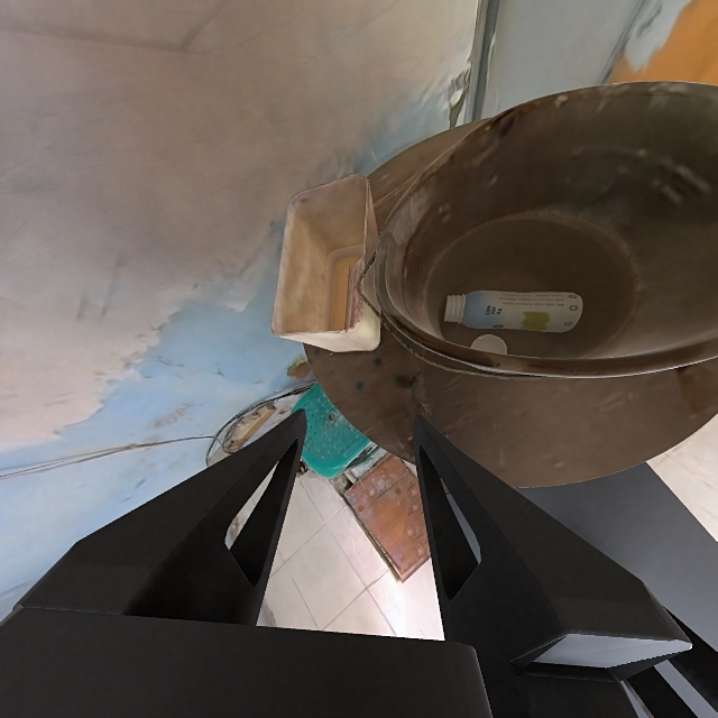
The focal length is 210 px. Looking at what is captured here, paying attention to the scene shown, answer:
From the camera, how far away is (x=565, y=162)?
19.3cm

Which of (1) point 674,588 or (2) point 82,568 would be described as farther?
(1) point 674,588

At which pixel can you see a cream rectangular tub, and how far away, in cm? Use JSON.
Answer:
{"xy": [319, 220], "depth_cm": 31.4}

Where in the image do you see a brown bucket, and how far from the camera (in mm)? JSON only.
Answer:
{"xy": [490, 244], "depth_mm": 239}

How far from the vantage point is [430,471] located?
0.301 feet

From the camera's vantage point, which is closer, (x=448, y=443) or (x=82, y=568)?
(x=82, y=568)

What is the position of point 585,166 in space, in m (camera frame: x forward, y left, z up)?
(0.190, -0.206, 0.175)

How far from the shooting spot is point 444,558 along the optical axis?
0.074 metres

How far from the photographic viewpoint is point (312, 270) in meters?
0.324

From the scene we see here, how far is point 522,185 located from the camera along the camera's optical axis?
215mm

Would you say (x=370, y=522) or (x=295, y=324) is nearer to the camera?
(x=295, y=324)

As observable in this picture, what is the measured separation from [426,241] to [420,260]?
21 mm

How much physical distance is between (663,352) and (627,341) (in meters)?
0.071

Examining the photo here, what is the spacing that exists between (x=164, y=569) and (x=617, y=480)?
97.1 centimetres

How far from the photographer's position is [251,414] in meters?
0.834

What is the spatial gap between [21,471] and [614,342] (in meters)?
0.961

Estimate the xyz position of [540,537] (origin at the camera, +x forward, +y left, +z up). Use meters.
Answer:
(0.042, -0.037, -0.036)

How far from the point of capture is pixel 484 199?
0.740ft

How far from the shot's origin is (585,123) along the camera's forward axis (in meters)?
0.172
